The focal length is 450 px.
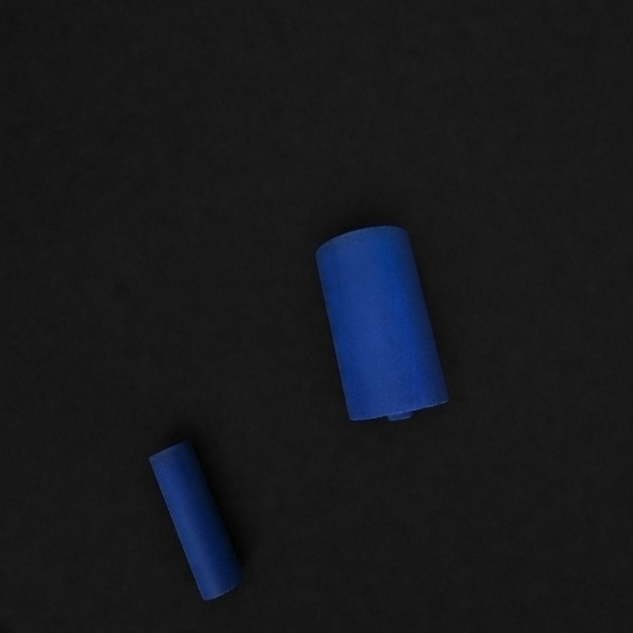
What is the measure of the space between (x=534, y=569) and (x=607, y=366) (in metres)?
0.07

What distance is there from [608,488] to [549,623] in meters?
0.05

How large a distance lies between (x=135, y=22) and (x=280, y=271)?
0.428ft

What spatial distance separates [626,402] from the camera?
0.522ft

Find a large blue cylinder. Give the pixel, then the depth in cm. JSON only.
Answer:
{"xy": [368, 316], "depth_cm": 13.6}

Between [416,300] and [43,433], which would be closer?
[416,300]

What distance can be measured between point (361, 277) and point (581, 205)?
0.323 ft

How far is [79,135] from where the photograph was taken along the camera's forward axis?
18.8 cm

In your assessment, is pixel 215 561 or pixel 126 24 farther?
pixel 126 24

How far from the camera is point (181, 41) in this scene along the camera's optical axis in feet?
0.63

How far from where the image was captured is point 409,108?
0.18m

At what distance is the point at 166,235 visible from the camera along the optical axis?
0.18 meters

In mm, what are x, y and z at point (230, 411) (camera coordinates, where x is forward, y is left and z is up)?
(166, 32, -35)

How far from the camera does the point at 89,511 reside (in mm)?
163

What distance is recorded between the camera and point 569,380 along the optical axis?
0.529 ft

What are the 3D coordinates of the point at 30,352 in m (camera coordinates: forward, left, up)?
(0.174, 0.111, -0.014)

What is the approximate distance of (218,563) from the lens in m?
0.14

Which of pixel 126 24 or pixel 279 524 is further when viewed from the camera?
pixel 126 24
